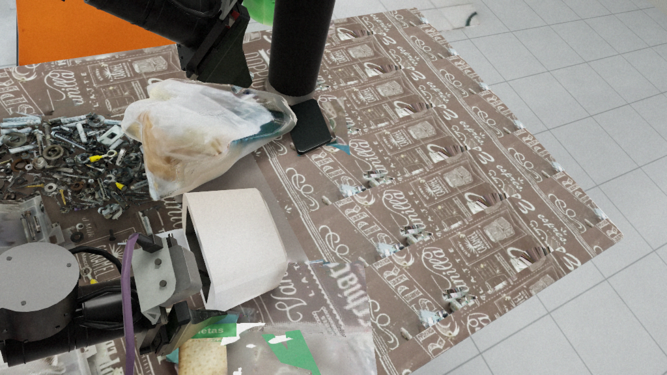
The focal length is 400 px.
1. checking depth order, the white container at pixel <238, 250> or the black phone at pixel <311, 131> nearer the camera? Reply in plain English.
Checking the white container at pixel <238, 250> against the black phone at pixel <311, 131>, the one with less depth is the white container.
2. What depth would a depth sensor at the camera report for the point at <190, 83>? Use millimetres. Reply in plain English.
Looking through the camera, the point at <190, 83> is about 664 mm away.
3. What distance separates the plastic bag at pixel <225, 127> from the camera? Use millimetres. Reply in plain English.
The plastic bag at pixel <225, 127> appears at a camera distance of 623 mm.
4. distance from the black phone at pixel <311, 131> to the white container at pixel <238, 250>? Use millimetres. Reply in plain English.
As the crow flies, the black phone at pixel <311, 131> to the white container at pixel <238, 250> is 308 mm.
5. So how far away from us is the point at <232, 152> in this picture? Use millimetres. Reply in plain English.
The point at <232, 152> appears at a camera distance of 590 mm.
